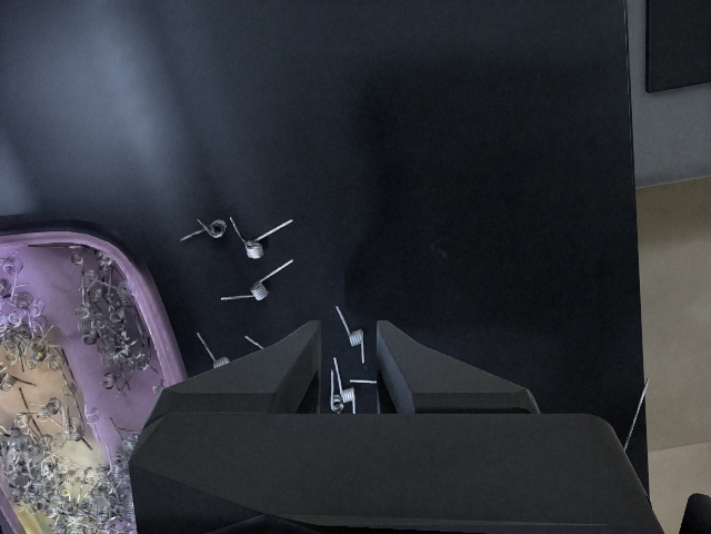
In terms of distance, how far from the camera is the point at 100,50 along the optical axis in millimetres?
168

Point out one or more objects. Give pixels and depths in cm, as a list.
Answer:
- torsion spring [251, 248]: 18.7 cm

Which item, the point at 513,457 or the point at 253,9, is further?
the point at 253,9

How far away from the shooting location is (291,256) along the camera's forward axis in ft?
0.636

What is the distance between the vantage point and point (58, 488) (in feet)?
0.752

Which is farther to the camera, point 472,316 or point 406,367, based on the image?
point 472,316

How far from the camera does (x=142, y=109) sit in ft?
0.574

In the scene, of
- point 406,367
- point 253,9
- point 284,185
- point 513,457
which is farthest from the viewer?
point 284,185

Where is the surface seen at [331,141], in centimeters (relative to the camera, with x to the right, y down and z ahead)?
(-0.6, -3.2, 17.9)

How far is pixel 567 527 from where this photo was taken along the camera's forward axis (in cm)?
8.4

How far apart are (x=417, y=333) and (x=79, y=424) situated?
0.354 ft

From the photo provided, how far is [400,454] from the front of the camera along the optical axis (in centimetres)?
9.9

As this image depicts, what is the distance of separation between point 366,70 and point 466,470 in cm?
10.7

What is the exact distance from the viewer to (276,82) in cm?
17.2

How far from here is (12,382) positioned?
0.206 meters

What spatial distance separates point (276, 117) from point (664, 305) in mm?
1180

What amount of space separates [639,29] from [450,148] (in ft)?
2.476

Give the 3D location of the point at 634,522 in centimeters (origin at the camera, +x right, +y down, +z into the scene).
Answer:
(3.4, 3.1, 8.5)
